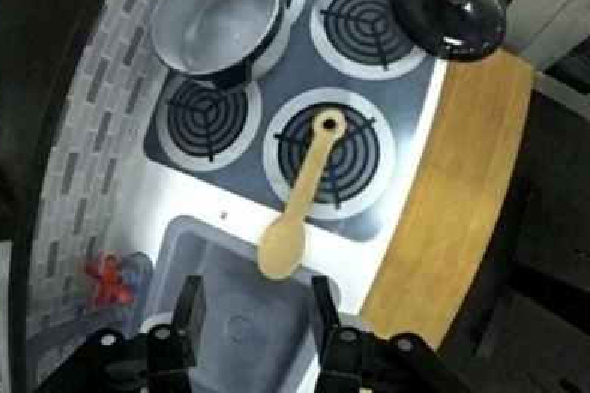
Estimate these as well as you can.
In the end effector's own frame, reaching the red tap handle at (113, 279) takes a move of 14.5 cm left, 7.9 cm down and 12.4 cm forward.
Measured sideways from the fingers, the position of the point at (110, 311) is 15.6 cm left.
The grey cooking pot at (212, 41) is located 26.7 cm from the end effector's fingertips.
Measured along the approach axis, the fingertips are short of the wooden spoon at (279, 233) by 13.2 cm.
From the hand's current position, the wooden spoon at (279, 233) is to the right.
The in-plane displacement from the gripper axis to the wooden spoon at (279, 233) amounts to 1.6 cm right and 3.0 cm down.
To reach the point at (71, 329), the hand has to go left.
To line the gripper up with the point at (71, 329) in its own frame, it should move 17.1 cm left and 10.1 cm down.
